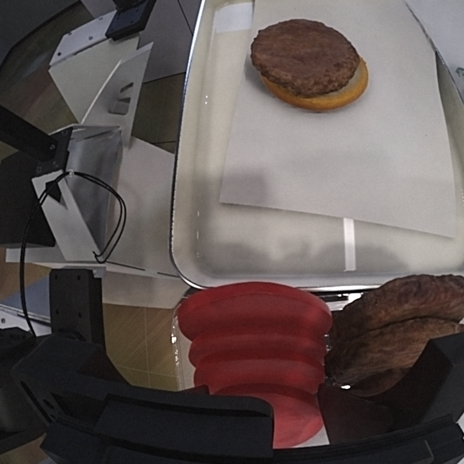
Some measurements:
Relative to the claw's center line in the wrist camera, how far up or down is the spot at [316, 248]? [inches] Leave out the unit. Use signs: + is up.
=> 3
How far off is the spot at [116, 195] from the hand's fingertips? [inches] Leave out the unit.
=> 15
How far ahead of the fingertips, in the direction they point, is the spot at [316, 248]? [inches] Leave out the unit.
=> 3
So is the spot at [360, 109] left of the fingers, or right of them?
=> right
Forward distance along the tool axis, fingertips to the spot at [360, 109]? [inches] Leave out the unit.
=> 4
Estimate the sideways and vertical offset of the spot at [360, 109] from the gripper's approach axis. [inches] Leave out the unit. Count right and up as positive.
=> [3, 7]
